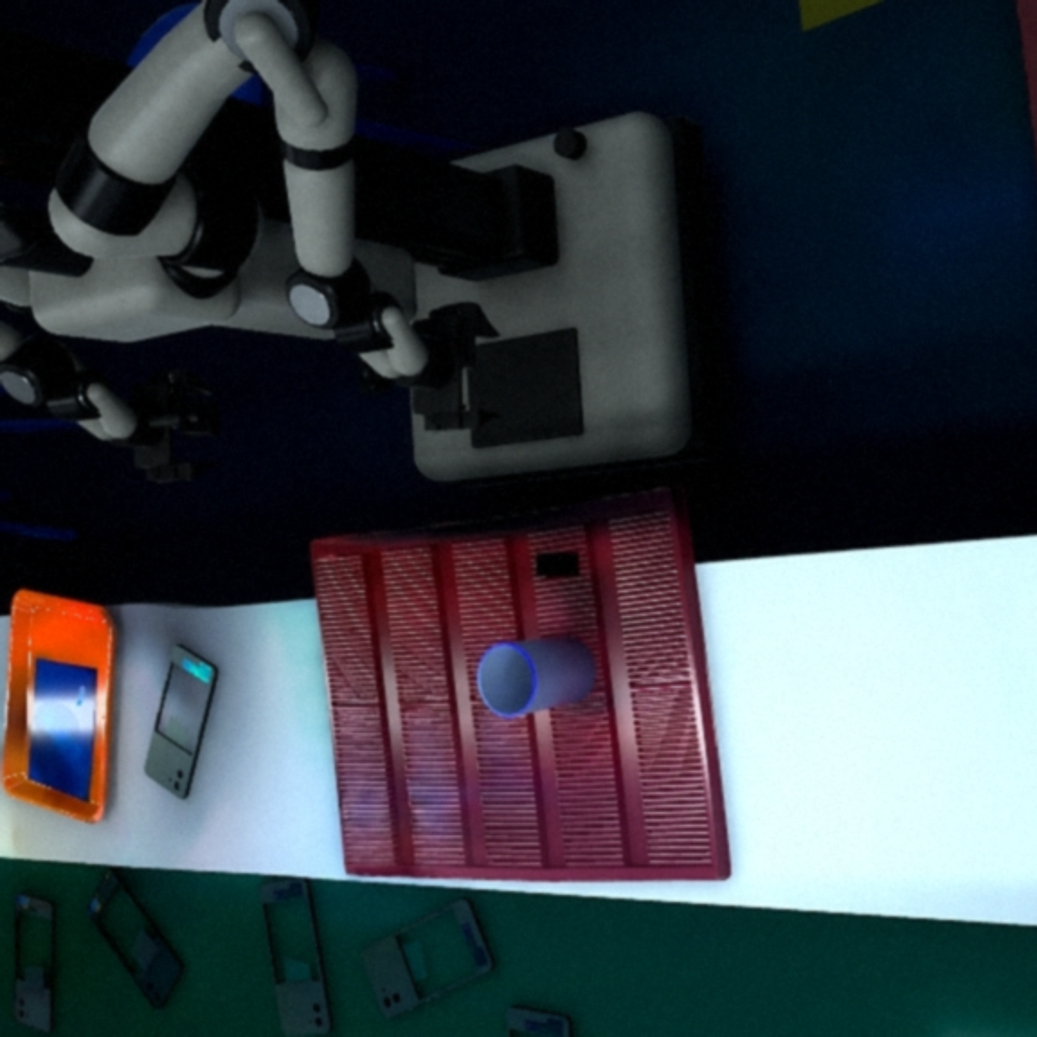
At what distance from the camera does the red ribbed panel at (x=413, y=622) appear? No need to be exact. 5 feet or so.
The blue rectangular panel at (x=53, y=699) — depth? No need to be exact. 6 feet or so.
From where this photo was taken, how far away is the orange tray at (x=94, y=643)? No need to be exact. 5 feet or so.
